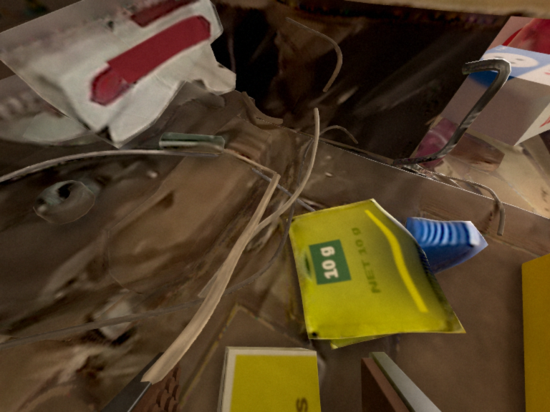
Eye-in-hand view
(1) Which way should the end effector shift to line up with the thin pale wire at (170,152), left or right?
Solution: Left.
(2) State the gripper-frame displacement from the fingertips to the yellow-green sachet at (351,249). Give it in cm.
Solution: Right 3.5 centimeters, then up 3.6 centimeters, then forward 2.9 centimeters.
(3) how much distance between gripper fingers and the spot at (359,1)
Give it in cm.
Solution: 18.9 centimeters.
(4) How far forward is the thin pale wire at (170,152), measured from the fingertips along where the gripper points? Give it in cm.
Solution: 4.4 centimeters.
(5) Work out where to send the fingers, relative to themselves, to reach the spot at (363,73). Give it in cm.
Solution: Right 6.5 centimeters, then up 15.6 centimeters, then forward 8.1 centimeters.
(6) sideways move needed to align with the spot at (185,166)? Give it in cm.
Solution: Left 4.9 centimeters.
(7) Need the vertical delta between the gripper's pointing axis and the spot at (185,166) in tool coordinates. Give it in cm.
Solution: Up 7.9 centimeters.
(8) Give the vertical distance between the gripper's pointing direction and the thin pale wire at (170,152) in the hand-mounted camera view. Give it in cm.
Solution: Up 8.5 centimeters.
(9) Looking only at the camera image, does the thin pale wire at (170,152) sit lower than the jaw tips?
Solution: No.
